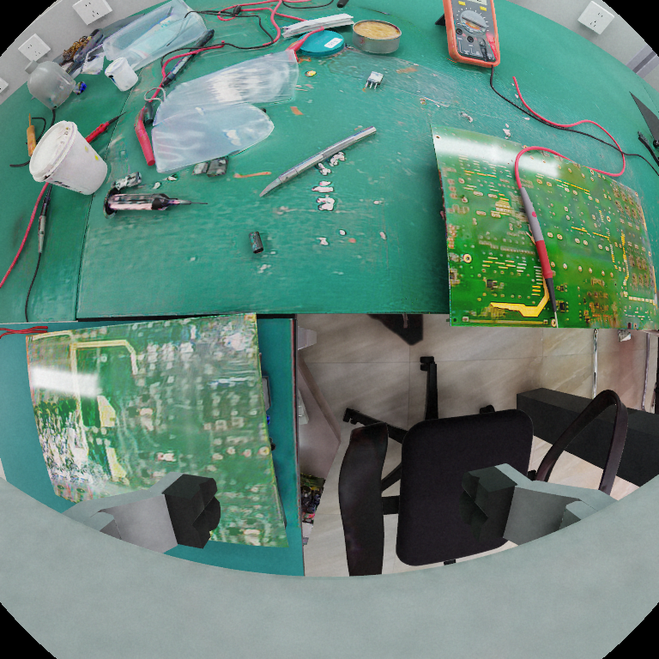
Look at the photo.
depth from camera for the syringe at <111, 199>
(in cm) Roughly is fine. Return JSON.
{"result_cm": 25}
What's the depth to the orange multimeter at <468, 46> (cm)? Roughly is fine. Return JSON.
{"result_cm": 24}
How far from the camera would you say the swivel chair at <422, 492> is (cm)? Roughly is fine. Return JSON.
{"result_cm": 53}
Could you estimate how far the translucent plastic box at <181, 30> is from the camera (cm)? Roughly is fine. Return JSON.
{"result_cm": 25}
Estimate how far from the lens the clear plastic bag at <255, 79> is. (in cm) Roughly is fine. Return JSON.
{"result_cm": 26}
